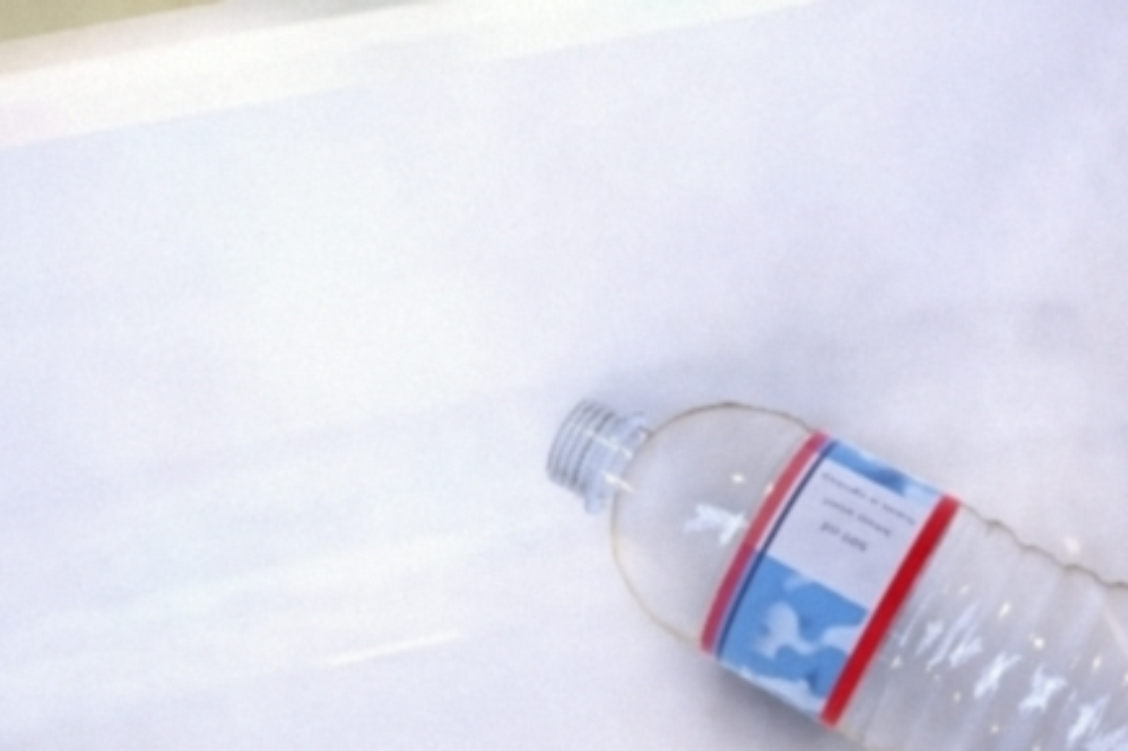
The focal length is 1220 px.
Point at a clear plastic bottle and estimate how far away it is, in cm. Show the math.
Position in the image: (747, 505)
Edges: (847, 740), (963, 504)
Apparent size = √((963 − 847)² + (740 − 504)²) = 263 px
Actual size ≈ 6.5 cm
Distance = focal length × actual size ÷ apparent size = 1220 × 6.5 ÷ 263 = 30.2 cm
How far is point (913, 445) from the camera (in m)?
0.38
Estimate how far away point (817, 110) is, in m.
0.30
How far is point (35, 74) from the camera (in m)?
0.26
